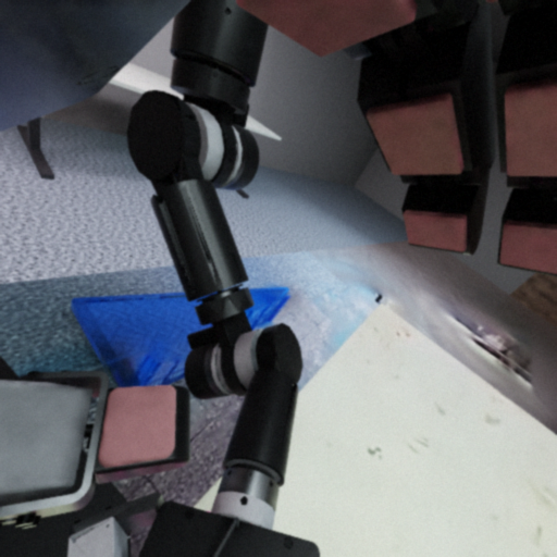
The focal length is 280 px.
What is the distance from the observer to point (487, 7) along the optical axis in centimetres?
6.8

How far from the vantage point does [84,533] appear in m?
0.17

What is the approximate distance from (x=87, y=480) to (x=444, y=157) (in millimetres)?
140

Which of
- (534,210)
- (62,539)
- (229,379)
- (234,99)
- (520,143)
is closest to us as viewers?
(520,143)

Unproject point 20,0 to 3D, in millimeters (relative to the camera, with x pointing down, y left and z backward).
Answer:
(-12, 11, -12)

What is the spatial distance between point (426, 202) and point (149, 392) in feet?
0.41

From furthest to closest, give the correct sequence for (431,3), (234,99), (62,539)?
(62,539), (234,99), (431,3)

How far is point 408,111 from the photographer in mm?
79

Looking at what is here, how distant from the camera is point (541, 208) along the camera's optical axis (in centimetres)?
9.2

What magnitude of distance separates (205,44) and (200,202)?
0.17m

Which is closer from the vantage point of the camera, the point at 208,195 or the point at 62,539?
the point at 208,195

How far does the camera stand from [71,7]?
0.048 feet

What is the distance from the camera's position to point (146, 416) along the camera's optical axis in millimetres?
89

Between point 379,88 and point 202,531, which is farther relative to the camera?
point 202,531

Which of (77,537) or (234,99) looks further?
(234,99)

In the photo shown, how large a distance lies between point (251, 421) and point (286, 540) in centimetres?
7.7

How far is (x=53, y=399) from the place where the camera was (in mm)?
85

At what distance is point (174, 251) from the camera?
312mm

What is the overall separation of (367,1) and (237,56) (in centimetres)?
34.3

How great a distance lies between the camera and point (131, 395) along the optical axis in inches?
3.59

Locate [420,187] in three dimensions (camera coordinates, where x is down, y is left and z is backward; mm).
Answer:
(-38, -60, -118)

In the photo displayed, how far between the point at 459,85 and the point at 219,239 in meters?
0.27

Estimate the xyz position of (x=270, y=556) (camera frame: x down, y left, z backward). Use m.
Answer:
(0.169, 0.005, -0.172)
